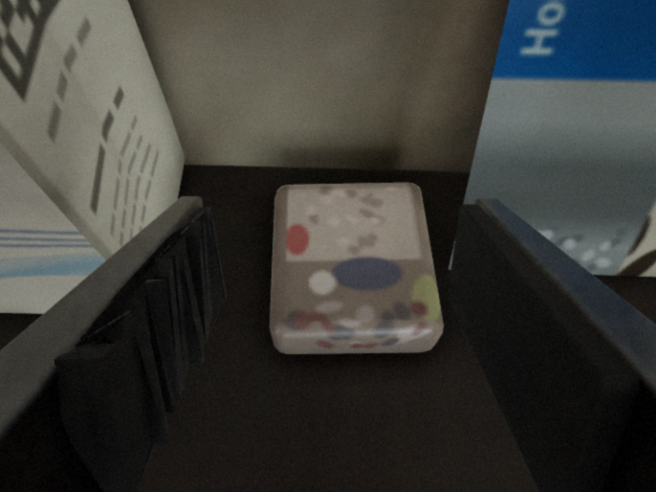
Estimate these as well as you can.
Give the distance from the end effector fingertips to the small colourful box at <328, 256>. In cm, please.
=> Approximately 6cm
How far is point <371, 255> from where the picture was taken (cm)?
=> Approximately 15cm
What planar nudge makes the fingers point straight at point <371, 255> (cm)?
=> 1cm right, 3cm down
